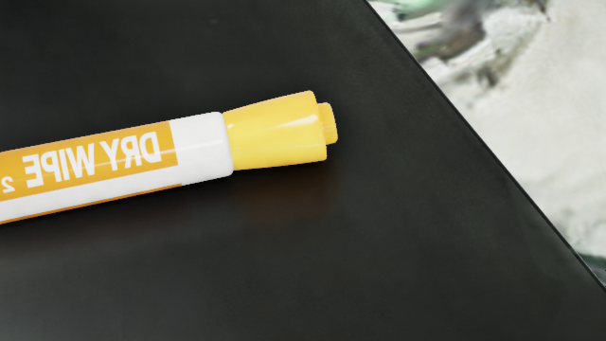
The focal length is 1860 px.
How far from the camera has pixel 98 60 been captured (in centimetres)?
49.0

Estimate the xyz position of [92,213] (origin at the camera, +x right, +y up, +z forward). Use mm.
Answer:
(-52, -11, 463)

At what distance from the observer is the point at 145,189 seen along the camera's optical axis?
0.456 metres

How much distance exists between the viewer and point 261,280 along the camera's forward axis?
1.478 feet

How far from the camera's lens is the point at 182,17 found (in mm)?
497

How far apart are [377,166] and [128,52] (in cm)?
7.5

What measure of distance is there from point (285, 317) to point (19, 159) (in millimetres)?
75

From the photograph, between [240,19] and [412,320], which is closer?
[412,320]

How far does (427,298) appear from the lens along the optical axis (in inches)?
17.57

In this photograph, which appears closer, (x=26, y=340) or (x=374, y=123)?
(x=26, y=340)

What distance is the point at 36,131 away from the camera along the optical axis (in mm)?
478

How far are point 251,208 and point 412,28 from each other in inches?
43.98

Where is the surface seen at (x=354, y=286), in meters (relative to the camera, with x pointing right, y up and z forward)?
(0.012, -0.028, 0.449)

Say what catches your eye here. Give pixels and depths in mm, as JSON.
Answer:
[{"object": "marker", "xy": [163, 160], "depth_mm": 452}]

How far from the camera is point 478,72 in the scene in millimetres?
1534

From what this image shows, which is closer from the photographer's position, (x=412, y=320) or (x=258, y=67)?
(x=412, y=320)

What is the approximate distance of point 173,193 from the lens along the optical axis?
466mm
